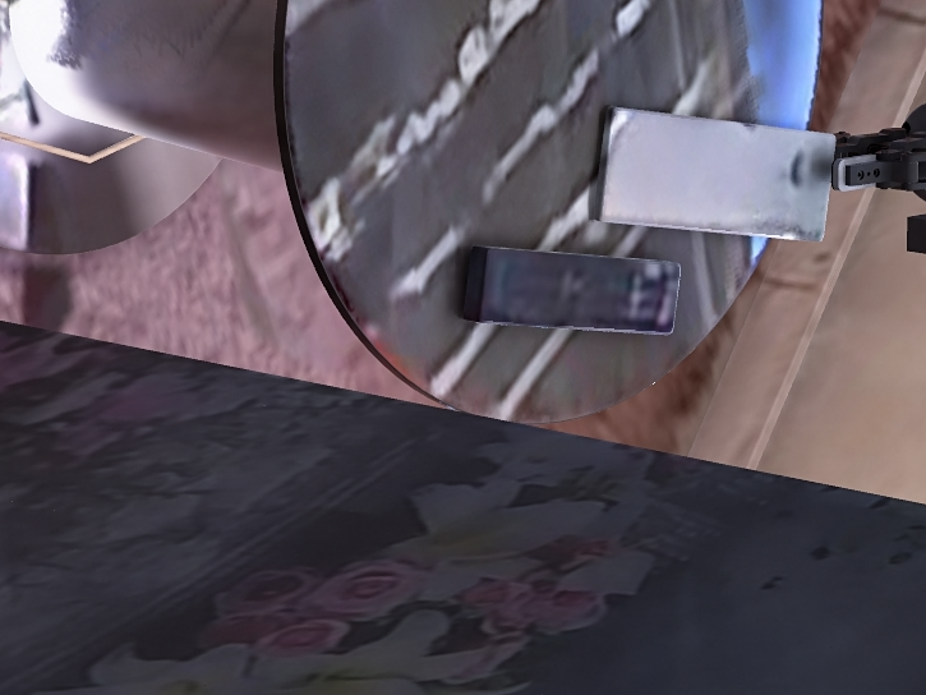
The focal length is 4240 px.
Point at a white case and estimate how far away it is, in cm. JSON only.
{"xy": [733, 198], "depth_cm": 285.0}
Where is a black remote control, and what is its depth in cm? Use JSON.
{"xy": [603, 307], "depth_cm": 275.4}
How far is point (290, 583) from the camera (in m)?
2.099
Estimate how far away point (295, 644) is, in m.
2.032
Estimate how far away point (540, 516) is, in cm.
211.3
